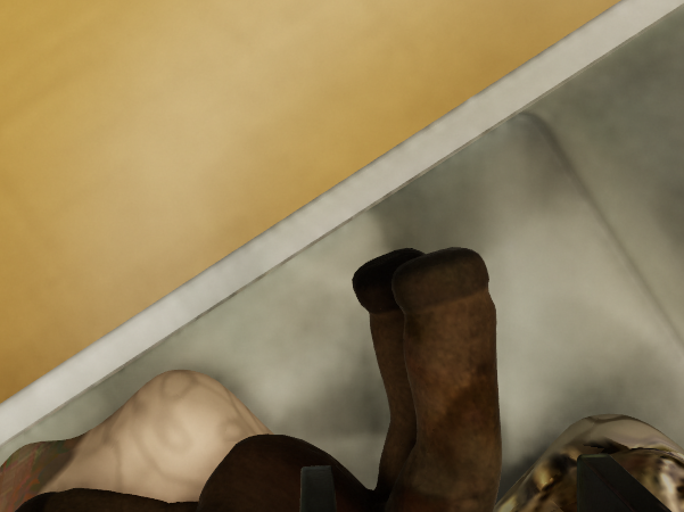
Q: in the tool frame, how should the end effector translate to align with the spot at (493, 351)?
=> right 0.018 metres, up 0.025 metres
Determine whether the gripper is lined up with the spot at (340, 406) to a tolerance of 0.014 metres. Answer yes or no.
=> no
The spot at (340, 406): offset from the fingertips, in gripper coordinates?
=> left 0.020 metres, down 0.021 metres, forward 0.126 metres
